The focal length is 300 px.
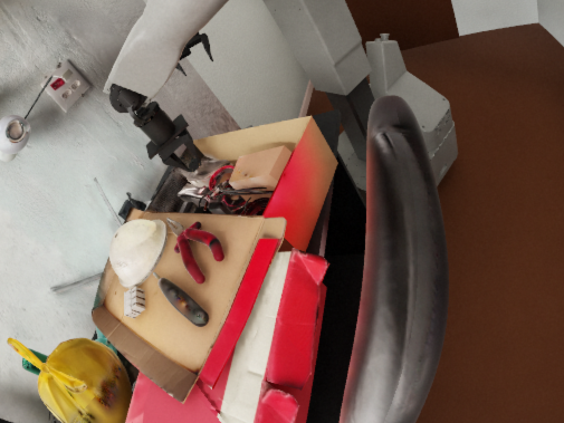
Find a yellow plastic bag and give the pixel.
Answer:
[101, 378]

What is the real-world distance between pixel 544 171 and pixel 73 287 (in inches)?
71.23

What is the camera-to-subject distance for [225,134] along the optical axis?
0.624 metres

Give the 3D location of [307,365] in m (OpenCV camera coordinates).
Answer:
(0.025, 0.163, 0.289)

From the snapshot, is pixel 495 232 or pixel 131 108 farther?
pixel 495 232

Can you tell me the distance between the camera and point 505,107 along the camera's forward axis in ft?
4.104

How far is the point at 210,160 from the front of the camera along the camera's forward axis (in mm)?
714

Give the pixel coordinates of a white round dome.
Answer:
(137, 252)

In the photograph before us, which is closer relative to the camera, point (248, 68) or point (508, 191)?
point (508, 191)

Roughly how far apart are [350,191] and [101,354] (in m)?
0.790

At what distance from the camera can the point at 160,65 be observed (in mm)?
392

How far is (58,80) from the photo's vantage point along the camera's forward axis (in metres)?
0.673

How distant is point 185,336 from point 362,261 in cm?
50.5

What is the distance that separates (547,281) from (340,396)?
0.868 meters

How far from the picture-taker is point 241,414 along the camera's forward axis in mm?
270

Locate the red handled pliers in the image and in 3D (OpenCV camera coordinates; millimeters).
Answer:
[182,247], at (-147, 54, 428)

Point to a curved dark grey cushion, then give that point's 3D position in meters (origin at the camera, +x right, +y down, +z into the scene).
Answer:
(391, 327), at (0.069, 0.077, 0.176)

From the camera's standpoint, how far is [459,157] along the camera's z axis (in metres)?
1.269

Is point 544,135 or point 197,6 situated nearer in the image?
point 197,6

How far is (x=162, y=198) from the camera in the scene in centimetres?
64.0

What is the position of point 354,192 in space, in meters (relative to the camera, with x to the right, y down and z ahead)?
(0.224, -0.057, 0.907)
